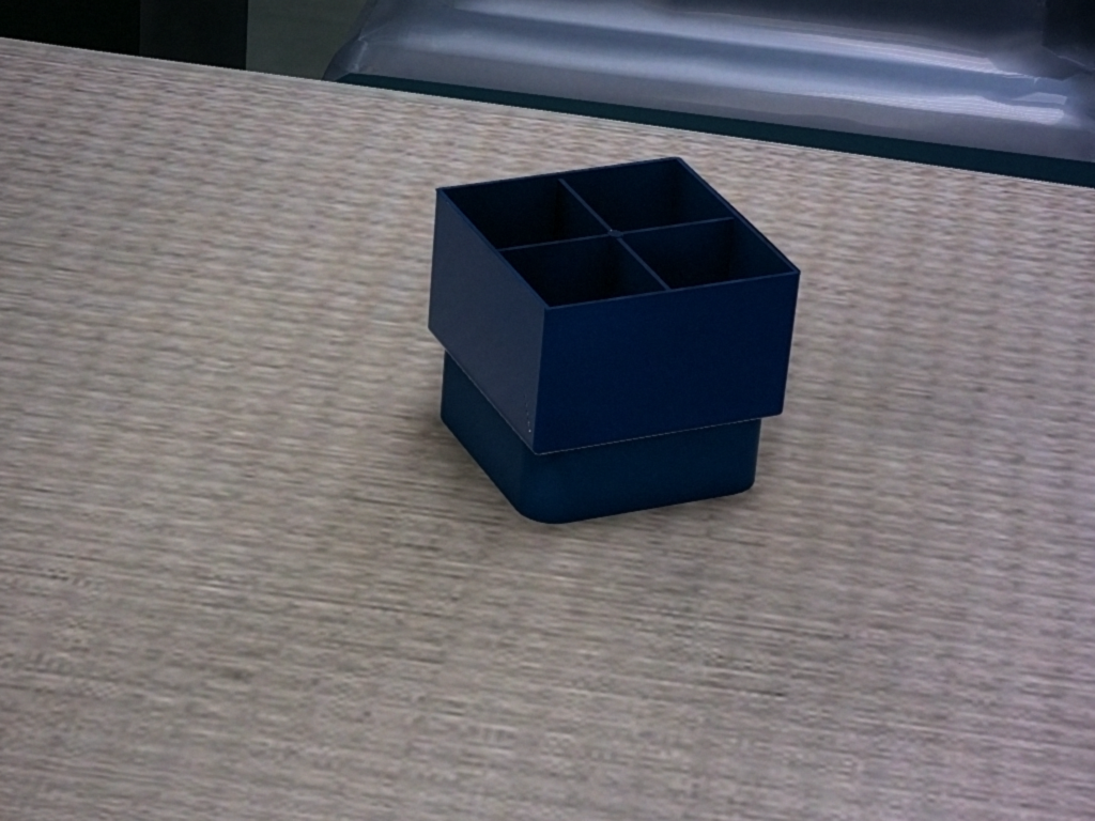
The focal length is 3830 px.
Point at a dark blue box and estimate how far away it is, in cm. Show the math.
Location: (614, 270)
Edge pixels: (443, 363), (795, 316)
Size in the image = sqrt((795 - 443)^2 + (363 - 316)^2) = 355 px
Real size: about 8.6 cm
Distance from the camera = focal length * real size / size in the image = 3830 * 8.6 / 355 = 92.8 cm
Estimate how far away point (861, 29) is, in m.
1.221
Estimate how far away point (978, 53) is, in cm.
121.8
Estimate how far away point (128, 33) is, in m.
1.222
